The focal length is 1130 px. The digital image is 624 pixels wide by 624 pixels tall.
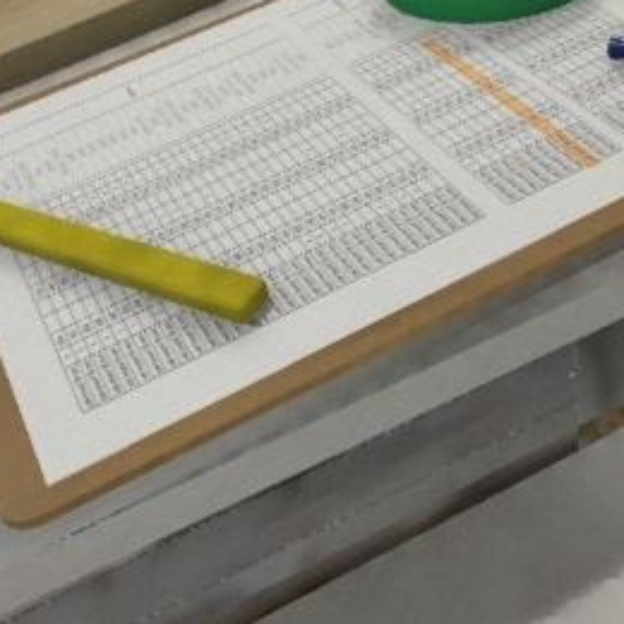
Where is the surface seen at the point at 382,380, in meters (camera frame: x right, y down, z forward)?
(0.022, 0.021, 0.347)

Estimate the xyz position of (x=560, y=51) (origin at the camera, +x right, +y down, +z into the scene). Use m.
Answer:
(0.094, -0.098, 0.417)

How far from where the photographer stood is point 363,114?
1.357 feet

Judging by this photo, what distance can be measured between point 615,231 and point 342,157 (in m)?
0.10

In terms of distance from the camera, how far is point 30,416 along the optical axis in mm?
334

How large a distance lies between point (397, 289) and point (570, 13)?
165mm

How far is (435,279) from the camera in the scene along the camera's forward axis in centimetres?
34.0

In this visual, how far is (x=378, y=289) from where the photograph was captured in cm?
34.2

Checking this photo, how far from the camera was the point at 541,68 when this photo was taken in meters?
0.41

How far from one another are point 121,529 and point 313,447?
0.06 metres

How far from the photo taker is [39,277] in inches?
15.03

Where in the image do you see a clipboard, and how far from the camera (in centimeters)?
[430, 202], 36.7 centimeters

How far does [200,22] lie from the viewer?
50.5 cm

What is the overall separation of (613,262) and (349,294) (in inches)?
3.49

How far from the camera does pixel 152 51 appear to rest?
485 mm
